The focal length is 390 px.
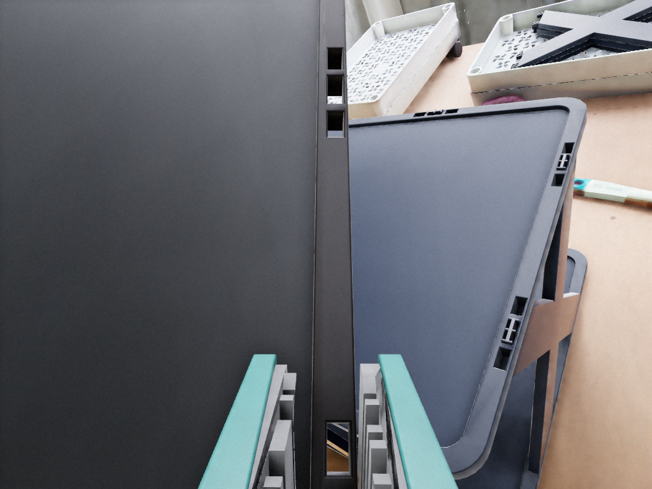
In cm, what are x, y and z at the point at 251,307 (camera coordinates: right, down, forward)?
(-1.8, 1.5, 9.6)

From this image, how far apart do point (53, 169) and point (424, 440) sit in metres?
0.12

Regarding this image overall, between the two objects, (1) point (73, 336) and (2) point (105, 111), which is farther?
(2) point (105, 111)

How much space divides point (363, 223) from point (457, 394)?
134 mm

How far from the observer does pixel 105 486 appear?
0.262 ft

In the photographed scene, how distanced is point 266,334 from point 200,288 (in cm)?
2.1

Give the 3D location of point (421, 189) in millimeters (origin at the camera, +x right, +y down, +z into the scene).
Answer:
(66, -38, 273)

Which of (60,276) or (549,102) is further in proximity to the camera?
(549,102)

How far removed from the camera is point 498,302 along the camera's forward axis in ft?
0.64

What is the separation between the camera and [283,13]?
14.3 centimetres

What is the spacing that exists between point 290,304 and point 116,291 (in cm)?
4.3

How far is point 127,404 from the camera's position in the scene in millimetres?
86

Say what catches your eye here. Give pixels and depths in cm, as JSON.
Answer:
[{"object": "dark x-shaped support", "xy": [561, 54], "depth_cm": 52.0}, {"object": "white tray", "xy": [433, 17], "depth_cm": 71.8}, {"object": "paintbrush", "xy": [583, 187], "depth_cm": 40.9}]

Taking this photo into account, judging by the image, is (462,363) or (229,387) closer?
(229,387)

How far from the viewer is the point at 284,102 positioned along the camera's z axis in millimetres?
124

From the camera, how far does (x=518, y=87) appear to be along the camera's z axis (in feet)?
1.76

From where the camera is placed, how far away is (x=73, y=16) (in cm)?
14.2

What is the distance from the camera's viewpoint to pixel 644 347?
300 millimetres
